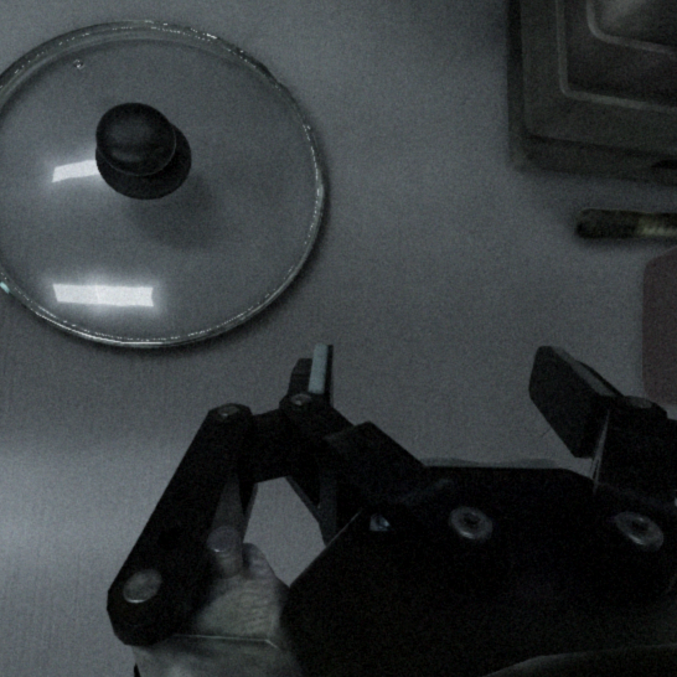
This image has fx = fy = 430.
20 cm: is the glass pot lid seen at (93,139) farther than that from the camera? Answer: Yes
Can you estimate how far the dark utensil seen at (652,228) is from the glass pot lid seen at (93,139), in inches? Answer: 17.0 in
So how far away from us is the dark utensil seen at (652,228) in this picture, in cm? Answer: 36.7 cm
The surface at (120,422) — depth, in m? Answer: 0.283 m
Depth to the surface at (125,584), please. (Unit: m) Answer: 0.064 m
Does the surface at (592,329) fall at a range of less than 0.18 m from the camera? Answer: No
